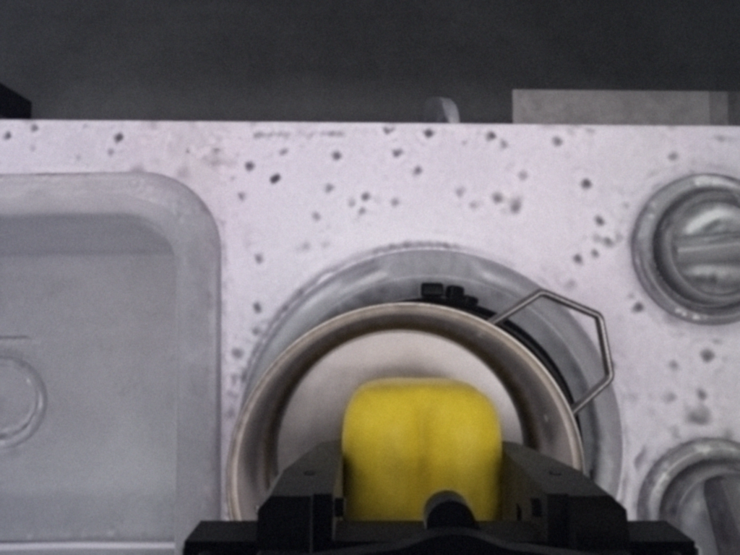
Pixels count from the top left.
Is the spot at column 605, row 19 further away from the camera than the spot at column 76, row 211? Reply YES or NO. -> YES.
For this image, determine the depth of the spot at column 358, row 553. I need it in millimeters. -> 84
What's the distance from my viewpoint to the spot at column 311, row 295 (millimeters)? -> 182
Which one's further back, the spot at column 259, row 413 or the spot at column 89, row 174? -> spot at column 89, row 174
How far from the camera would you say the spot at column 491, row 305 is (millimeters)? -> 183
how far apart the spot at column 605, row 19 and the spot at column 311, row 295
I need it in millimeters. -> 735
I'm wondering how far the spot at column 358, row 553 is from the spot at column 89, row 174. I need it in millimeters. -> 165
